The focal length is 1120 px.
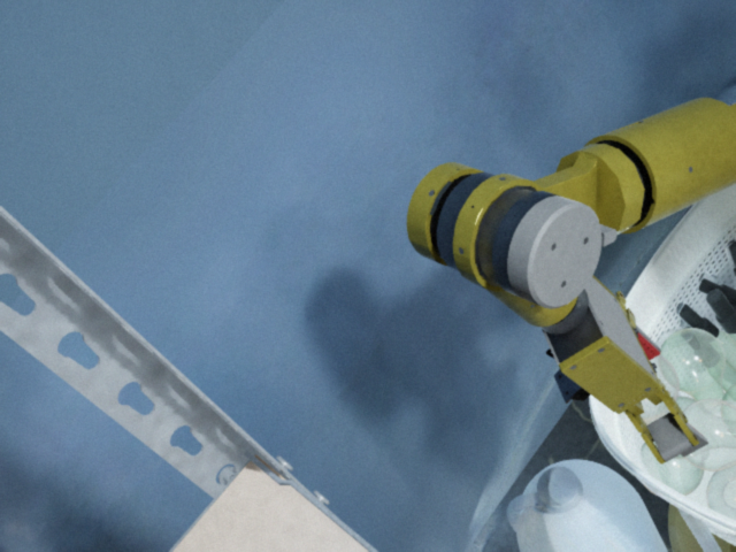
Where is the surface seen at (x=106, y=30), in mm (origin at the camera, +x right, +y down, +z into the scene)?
(-182, -171, 779)

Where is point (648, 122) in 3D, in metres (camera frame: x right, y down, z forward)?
(0.183, -0.100, 0.728)

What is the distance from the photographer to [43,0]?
29.08 inches

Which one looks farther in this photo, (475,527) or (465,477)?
(475,527)

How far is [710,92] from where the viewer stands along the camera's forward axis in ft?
4.847

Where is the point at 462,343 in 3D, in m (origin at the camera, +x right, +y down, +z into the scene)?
(0.108, 0.076, 1.269)

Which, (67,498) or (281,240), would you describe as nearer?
(67,498)

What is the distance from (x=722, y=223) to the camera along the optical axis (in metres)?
1.189

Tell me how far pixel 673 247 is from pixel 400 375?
31.5 centimetres

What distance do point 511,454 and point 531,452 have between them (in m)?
0.072

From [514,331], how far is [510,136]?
28.1cm

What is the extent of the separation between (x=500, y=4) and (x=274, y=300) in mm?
358

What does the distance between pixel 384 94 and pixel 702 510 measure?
46.2cm

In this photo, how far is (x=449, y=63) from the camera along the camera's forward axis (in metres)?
1.052

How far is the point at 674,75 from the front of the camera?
4.473ft

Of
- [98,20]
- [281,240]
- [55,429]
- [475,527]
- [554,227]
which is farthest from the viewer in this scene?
[475,527]

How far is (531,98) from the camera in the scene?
116.7cm

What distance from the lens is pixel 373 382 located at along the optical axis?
3.847 ft

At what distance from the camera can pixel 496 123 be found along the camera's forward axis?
1142 mm

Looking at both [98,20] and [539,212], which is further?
[98,20]

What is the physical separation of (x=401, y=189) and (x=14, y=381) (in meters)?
0.420

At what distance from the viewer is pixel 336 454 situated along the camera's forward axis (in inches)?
46.21

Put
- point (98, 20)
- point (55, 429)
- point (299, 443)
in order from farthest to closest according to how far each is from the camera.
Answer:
point (299, 443)
point (55, 429)
point (98, 20)
